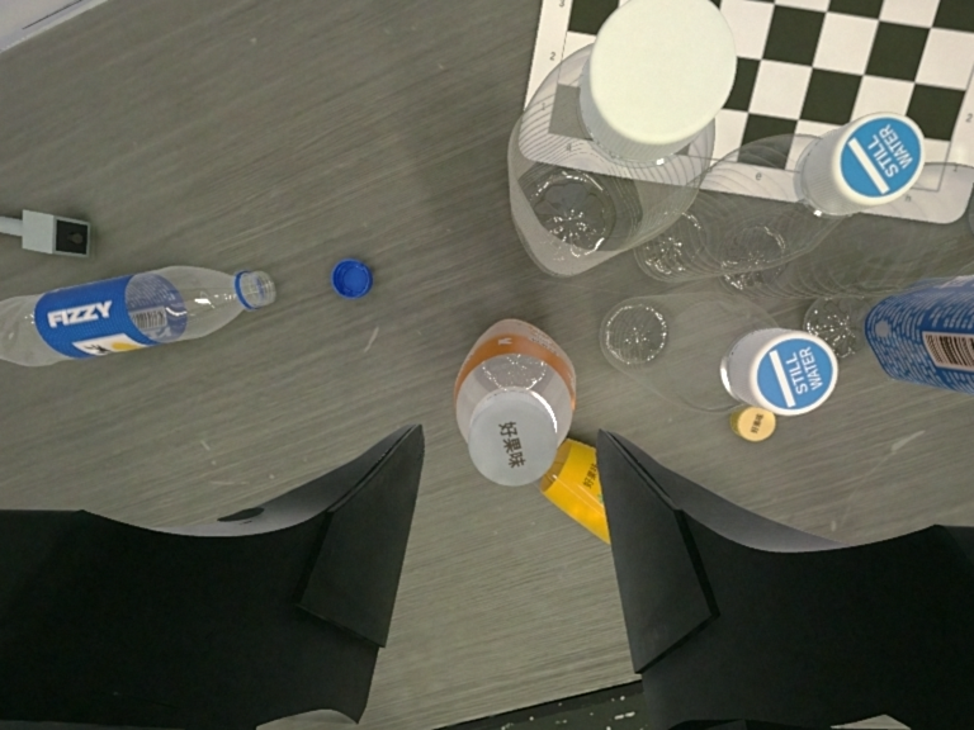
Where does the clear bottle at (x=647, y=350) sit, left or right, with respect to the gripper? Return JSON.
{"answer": "right"}
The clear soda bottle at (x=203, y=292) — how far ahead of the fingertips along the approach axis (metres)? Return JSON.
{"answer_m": 0.165}
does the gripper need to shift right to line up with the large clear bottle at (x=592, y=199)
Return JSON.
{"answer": true}
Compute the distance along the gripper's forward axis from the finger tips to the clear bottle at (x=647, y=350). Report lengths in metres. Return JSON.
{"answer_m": 0.074}
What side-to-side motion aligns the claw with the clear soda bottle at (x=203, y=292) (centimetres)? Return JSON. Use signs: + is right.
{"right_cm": -22.6}
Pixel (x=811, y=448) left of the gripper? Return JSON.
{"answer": false}
